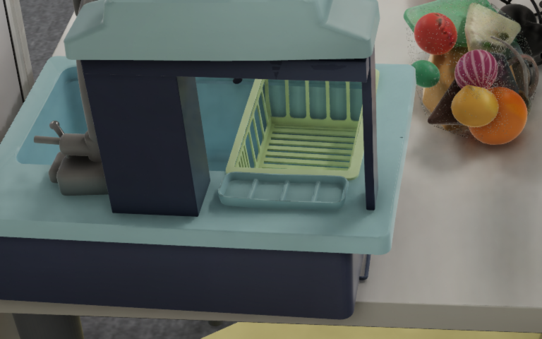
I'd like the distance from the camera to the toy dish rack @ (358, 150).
1.193 m
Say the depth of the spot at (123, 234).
1.142 m
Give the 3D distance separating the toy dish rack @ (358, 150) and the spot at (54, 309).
0.341 m
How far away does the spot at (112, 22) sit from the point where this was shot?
1.009 m
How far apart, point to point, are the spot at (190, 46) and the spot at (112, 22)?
0.065 m
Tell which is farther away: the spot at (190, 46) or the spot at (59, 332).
The spot at (59, 332)
